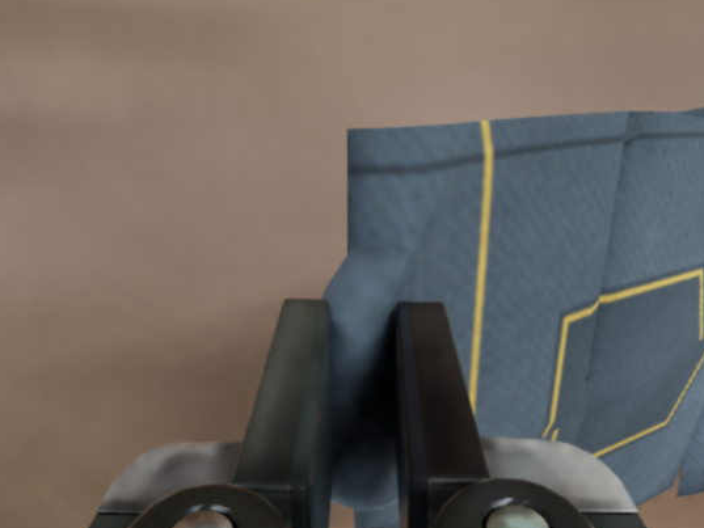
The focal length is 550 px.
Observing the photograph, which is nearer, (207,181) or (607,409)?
(607,409)

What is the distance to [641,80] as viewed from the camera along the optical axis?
333 millimetres

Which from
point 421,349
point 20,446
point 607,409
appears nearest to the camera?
point 421,349

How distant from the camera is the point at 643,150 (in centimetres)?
14.5

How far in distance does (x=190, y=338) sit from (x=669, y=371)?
0.24m

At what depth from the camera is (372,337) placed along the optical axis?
7.6 centimetres

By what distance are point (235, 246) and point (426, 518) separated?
0.955ft

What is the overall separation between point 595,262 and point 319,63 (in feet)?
0.79

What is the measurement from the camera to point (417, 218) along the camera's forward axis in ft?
0.28

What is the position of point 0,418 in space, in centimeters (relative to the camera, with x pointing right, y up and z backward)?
(-20.3, -9.0, -31.8)

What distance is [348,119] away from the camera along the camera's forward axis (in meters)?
0.33

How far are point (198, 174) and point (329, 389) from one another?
27.9 centimetres

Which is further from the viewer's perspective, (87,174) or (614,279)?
(87,174)

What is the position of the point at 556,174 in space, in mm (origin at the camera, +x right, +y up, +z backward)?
(44, 19, -121)

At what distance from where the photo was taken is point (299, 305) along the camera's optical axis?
0.08 meters

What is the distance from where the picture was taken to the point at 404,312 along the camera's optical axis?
7.6 cm

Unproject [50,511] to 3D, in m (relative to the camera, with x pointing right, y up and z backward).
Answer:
(-0.174, -0.143, -0.313)

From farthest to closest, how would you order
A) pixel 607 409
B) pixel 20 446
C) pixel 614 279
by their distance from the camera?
pixel 20 446, pixel 607 409, pixel 614 279

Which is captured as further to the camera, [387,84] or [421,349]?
[387,84]

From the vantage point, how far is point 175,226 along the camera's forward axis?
327 millimetres

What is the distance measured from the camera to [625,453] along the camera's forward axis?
19.3cm

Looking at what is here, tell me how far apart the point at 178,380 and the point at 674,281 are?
25.8cm

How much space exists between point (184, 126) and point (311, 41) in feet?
0.29
